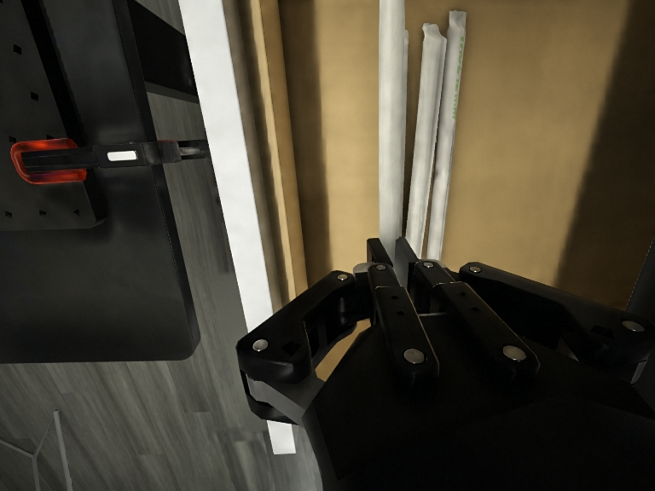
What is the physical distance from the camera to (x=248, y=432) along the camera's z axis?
1.411 m

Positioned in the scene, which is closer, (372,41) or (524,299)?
(524,299)

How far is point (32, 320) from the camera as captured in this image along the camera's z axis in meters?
0.256

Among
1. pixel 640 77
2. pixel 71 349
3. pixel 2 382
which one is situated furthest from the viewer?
pixel 2 382

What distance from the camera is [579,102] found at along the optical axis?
0.231 m

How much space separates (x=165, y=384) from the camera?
1.283m

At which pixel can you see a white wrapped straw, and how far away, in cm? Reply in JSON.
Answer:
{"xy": [446, 107], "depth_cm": 22.0}

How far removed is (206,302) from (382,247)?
44.17 inches

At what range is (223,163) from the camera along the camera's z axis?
14.1 cm

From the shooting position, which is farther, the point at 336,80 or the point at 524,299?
the point at 336,80

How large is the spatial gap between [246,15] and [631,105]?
30.8 cm

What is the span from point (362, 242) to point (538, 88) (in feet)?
0.627

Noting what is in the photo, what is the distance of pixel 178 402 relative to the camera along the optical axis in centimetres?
132.7

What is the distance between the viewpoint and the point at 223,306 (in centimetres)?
113.0

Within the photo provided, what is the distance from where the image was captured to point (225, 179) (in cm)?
14.4

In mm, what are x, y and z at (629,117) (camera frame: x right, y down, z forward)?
(255, -108, 235)

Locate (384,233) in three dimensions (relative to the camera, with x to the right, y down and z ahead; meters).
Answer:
(0.033, -0.007, 0.160)

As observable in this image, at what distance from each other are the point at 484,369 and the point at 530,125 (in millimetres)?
248
